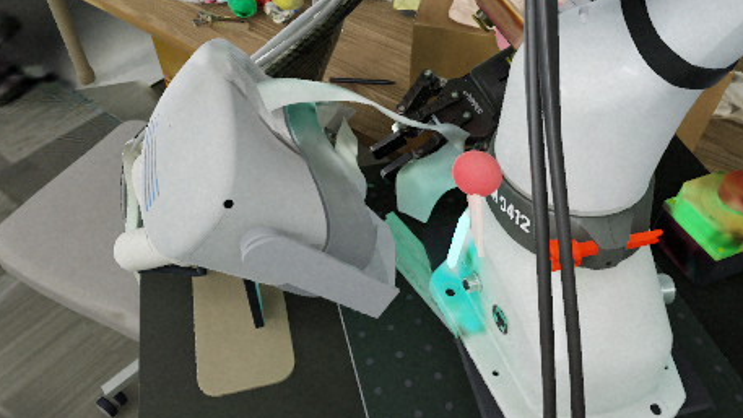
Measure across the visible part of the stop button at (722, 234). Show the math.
Actual size ≈ 9.7 cm
Edge pixels: (701, 177), (737, 272)
Apparent size = sqrt((737 - 701)^2 + (272 - 177)^2) = 102 px
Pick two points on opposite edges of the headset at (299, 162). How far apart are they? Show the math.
Actual size ≈ 14.7 cm
Edge pixels: (255, 281), (329, 83)
Apparent size = sqrt((329 - 255)^2 + (281 - 83)^2) = 211 px
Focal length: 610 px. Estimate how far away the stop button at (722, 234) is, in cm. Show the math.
Depth = focal length * actual size / apparent size = 610 * 9.7 / 102 = 58.0 cm
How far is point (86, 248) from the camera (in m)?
1.08
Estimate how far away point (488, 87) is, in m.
0.57
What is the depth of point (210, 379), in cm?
49.8
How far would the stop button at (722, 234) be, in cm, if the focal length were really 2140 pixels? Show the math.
Depth = focal length * actual size / apparent size = 2140 * 9.7 / 102 = 203.5 cm
